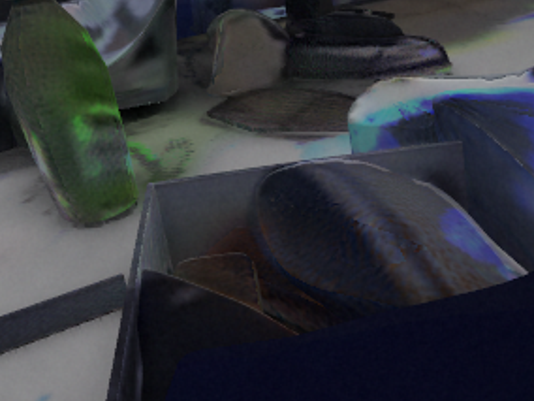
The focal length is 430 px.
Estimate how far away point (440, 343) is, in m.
0.078
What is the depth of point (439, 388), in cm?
6.9
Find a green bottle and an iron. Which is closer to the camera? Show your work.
Green bottle: at (61, 96), depth ~ 27.9 cm
Iron: at (313, 49), depth ~ 57.1 cm
Comparison: 27.9 < 57.1
Closer to the camera: green bottle
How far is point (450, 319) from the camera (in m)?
0.084
